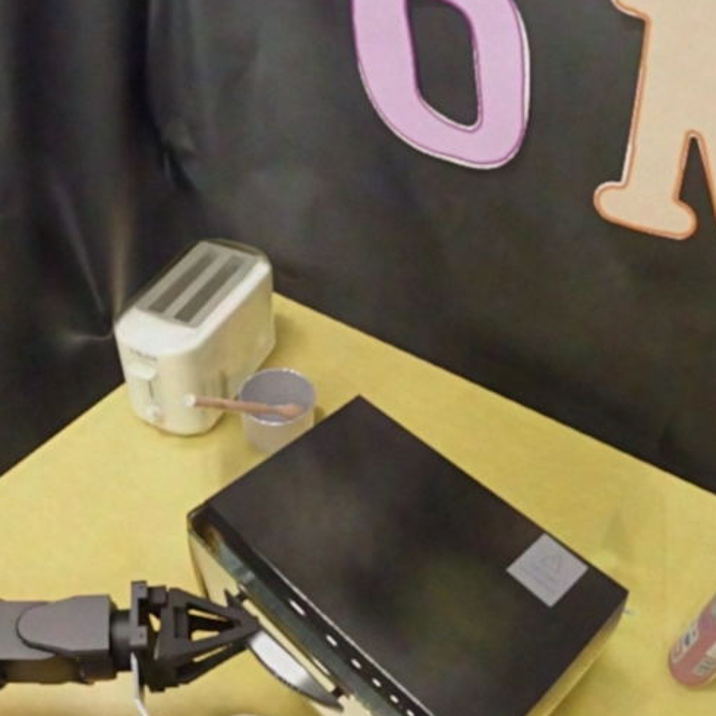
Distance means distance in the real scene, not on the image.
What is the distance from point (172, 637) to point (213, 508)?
0.149m

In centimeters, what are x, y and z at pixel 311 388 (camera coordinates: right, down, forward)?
(-6.2, 4.1, 99.1)

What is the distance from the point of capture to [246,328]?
1.010 meters

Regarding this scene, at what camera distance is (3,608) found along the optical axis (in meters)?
0.559

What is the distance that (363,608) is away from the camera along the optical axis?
612 mm

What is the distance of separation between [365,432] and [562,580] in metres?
0.248

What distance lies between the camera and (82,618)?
55.3cm

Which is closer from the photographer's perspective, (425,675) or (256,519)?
(425,675)

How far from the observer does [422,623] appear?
0.604 metres

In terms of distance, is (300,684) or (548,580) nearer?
(300,684)

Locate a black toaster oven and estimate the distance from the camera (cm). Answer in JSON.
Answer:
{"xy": [437, 615], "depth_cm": 60.9}

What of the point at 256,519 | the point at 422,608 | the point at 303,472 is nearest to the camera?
the point at 422,608

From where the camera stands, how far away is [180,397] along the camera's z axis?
3.089ft

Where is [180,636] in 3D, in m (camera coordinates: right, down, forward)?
(-0.136, 0.228, 0.565)

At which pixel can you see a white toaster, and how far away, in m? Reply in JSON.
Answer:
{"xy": [189, 349], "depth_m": 0.895}

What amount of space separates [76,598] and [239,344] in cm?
49.5

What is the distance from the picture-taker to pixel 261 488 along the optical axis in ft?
2.291

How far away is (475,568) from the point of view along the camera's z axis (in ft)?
2.114

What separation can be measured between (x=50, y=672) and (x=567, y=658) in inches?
16.86
